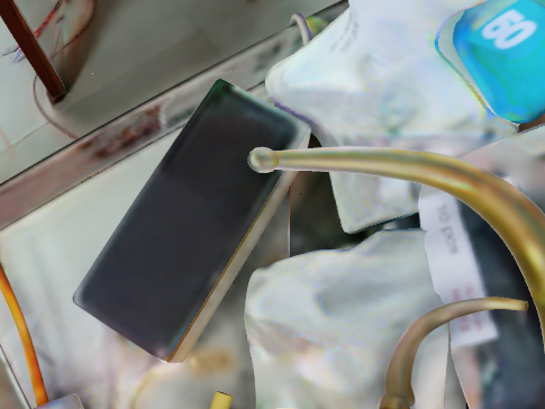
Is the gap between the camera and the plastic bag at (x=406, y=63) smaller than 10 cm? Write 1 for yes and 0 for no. 0
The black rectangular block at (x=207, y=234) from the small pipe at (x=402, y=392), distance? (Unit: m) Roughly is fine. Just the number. 0.11
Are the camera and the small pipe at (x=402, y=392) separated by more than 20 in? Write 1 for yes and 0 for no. 0
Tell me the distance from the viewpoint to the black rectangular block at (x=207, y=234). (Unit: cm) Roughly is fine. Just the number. 27
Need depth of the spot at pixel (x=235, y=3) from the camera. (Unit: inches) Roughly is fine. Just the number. 44
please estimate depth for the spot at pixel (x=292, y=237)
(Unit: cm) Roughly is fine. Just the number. 31
